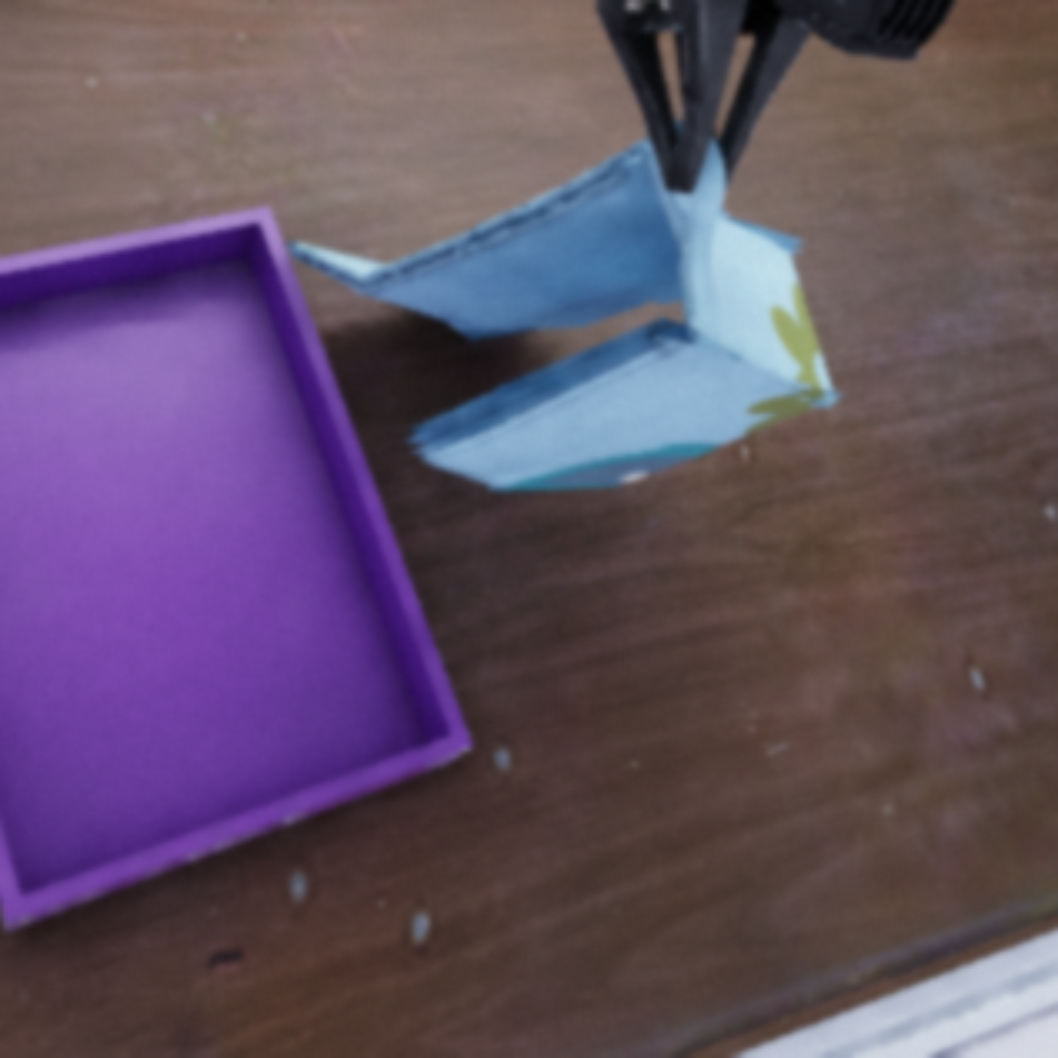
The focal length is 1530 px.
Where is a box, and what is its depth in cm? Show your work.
Location: (235, 585)
Endpoints: (68, 244), (240, 844)
Apparent span = sqrt((240 - 68)**2 + (844 - 244)**2) = 624 px
Real span ~ 29.3 cm
Distance from the camera = focal length * real span / apparent span = 1530 * 29.3 / 624 = 71.8 cm
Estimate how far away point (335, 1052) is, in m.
0.670
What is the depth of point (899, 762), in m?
0.819
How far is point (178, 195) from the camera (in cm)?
80.8
